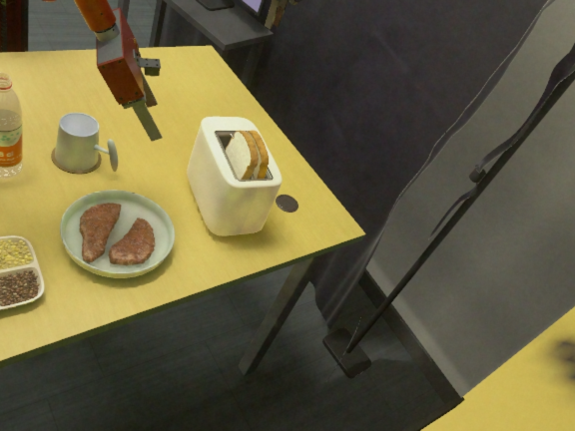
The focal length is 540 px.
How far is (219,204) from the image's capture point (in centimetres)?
109.6

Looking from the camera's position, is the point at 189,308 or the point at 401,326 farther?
the point at 401,326

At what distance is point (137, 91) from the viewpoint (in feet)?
2.806

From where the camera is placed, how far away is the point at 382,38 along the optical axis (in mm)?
1605

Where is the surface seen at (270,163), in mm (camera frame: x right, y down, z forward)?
(-36, -110, 1131)

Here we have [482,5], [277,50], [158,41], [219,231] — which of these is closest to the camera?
[219,231]

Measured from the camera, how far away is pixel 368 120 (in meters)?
1.715

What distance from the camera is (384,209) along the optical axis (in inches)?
67.72

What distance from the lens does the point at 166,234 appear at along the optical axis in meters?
1.108

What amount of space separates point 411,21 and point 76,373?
141.6cm

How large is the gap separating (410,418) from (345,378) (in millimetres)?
267

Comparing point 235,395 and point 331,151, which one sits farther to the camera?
point 331,151

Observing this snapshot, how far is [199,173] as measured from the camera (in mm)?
1166

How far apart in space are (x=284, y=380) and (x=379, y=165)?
794 mm

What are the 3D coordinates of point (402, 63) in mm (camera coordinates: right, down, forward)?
(336, -444, 1562)

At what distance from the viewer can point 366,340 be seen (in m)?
2.064

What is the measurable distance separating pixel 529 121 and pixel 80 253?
1017mm

